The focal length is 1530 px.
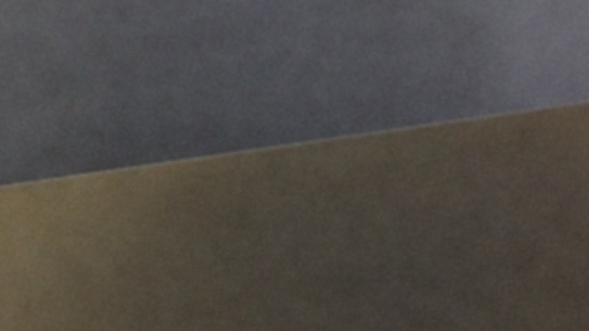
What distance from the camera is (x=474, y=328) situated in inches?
7.98

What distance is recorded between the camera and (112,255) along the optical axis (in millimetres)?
225

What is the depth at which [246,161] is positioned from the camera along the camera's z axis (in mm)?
242

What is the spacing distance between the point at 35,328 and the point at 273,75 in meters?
0.108

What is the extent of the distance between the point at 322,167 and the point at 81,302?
1.78 inches

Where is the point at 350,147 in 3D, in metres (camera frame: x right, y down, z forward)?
(0.009, -0.003, 0.242)

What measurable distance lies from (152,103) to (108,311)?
0.328 ft

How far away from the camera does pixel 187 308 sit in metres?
0.213

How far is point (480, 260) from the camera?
214 mm

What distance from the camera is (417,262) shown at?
21.6cm

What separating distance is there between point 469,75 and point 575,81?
0.022 meters

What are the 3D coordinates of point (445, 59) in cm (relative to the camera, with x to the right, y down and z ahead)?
(3.0, -2.1, 30.9)

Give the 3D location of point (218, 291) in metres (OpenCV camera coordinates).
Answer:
(-0.011, 0.018, 0.215)

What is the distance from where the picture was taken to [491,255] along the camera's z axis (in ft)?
0.706

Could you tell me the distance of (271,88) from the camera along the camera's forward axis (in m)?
0.309

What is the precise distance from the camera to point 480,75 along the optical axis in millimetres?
311
